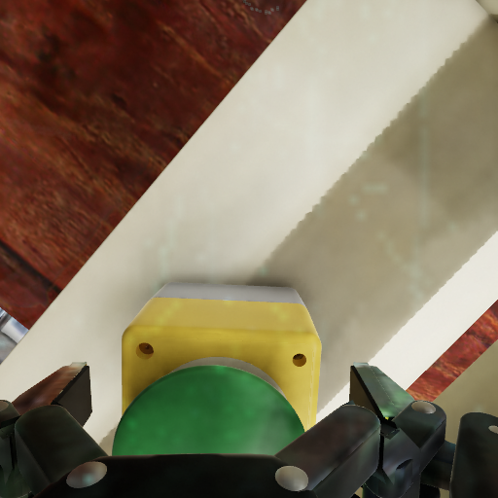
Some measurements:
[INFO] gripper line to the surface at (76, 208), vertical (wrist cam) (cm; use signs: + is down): -4.3
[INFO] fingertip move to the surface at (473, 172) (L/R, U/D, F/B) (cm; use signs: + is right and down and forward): (+11.7, -7.7, +4.3)
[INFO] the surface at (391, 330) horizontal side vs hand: right
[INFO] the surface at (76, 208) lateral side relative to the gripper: left
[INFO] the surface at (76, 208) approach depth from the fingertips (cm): 31.1
